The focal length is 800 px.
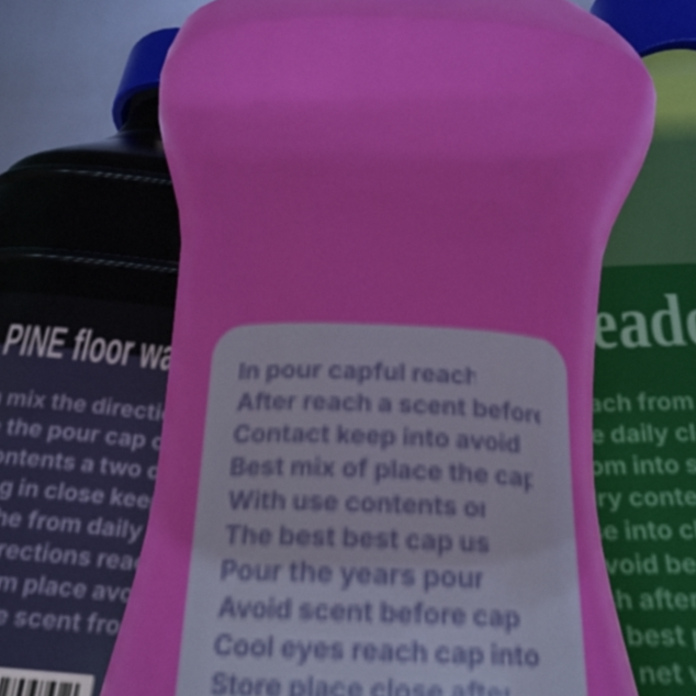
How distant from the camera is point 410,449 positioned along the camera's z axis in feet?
0.315

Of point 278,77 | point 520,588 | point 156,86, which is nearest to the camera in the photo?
point 520,588

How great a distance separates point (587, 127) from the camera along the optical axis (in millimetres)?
114

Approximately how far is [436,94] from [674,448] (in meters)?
0.070

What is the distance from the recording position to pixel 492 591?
9.1cm

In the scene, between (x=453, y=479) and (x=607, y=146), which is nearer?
(x=453, y=479)

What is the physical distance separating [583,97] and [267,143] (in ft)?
0.149

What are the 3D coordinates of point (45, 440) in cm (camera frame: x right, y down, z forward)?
(-4.9, 1.5, 13.2)

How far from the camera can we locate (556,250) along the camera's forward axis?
0.355 ft

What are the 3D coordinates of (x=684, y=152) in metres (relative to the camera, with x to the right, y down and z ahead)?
(0.064, -0.037, 0.153)

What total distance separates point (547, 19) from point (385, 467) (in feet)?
0.233

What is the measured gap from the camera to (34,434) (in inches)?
5.23

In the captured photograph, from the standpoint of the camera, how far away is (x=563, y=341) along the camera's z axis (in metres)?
0.105

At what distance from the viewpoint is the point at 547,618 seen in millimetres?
91

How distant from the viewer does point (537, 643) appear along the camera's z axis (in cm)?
9.0

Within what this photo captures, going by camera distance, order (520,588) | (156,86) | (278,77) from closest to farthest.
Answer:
(520,588), (278,77), (156,86)

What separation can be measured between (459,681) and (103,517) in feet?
0.220

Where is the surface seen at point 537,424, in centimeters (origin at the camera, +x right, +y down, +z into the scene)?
(2.4, 1.0, 10.0)

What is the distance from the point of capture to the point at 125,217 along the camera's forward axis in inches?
5.93

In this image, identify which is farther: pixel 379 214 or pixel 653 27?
pixel 653 27

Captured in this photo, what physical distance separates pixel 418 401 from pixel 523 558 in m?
0.022

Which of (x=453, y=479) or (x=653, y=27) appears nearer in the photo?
(x=453, y=479)

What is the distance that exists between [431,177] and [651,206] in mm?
61
